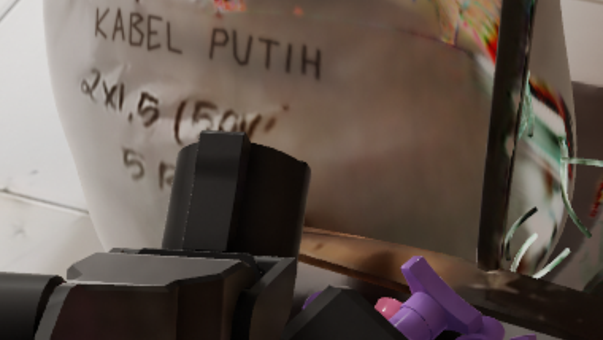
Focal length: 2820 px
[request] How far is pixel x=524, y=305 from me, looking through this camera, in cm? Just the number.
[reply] 144
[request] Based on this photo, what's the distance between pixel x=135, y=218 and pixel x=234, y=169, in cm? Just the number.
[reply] 45
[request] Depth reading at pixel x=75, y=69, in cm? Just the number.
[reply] 155
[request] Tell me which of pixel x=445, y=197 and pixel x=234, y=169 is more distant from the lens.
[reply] pixel x=445, y=197
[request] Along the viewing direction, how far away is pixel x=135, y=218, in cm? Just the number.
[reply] 158
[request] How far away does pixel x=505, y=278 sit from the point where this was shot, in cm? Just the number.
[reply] 146
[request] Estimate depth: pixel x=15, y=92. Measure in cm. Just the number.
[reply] 185
